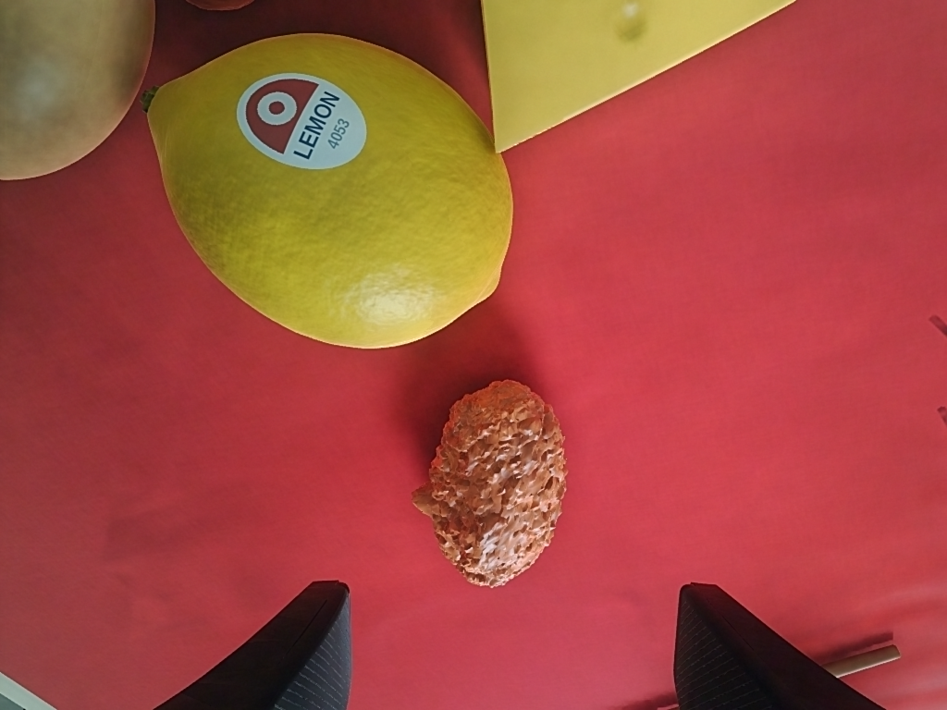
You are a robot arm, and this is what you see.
alignment move for the brown chopstick at pixel (839, 670)? Round it.
Answer:
Right 5 inches, down 4 inches.
Are the gripper and point (927, 232) aligned to within 2 inches? (Y/N)
Answer:
N.
how much further forward from the jaw tips to point (927, 232)
Round it.
Answer:
2 inches.
